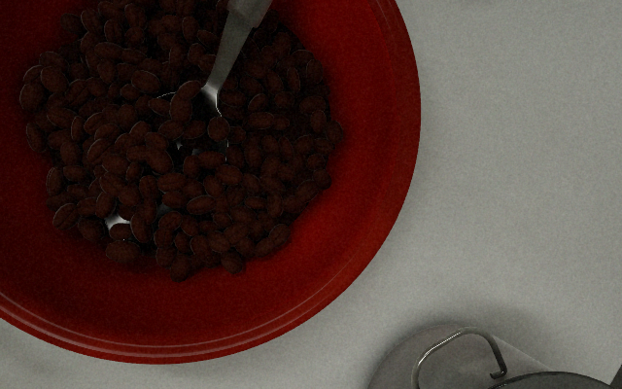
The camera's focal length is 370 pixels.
(1) Which one is less deep in the scene, the spot at (247,247) or the spot at (576,316)?
A. the spot at (576,316) B. the spot at (247,247)
Solution: B
(2) Which one is less deep in the scene, the spot at (561,102) or the steel cooking pot at (490,357)?
A. the steel cooking pot at (490,357) B. the spot at (561,102)
Solution: A
(3) Which one is less deep in the scene, the spot at (180,325) or the spot at (235,84)?
A. the spot at (235,84) B. the spot at (180,325)
Solution: B
